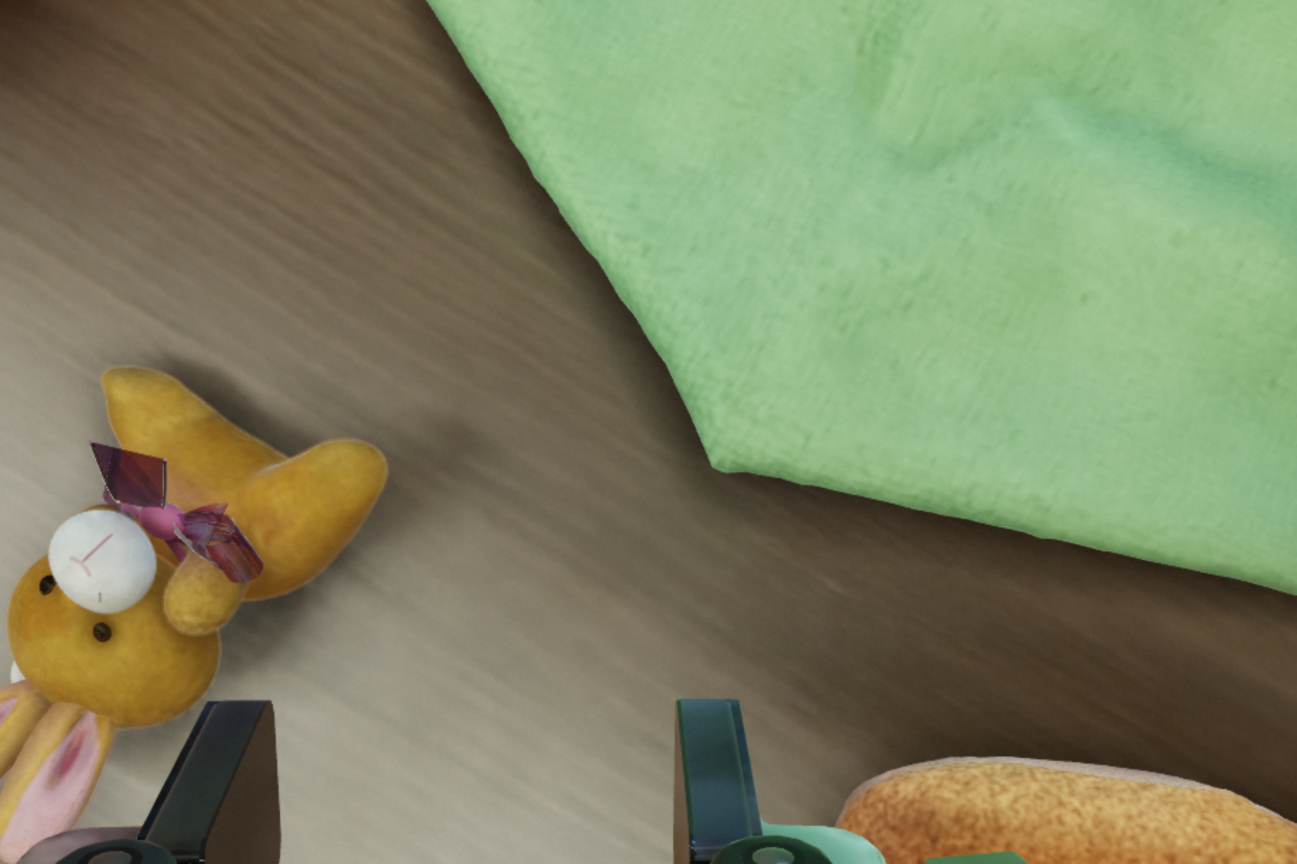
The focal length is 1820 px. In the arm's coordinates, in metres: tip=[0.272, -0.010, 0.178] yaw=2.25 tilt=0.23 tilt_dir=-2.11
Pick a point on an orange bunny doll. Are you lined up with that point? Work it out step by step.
Orange bunny doll: pixel (166, 515)
Where the gripper would land: (568, 634)
Error right in the image: about -0.061 m
Error up in the image: about 0.023 m
Image right, in the arm's axes = (cos(yaw), sin(yaw)) = (cos(2.25), sin(2.25)) = (-0.628, 0.778)
Image up, in the arm's axes = (-sin(yaw), cos(yaw)) = (-0.778, -0.628)
Move = error right * image right + error up * image up = -0.061 * (-0.628, 0.778) + 0.023 * (-0.778, -0.628) = (0.020, -0.062) m
New position = tip + move = (0.272, -0.010) + (0.020, -0.062) = (0.292, -0.072) m
Distance to move = sqrt(0.020^2 + (-0.062)^2) = 0.065 m
Lined up (within 0.02 m)? 0.065 >= 0.02, so no
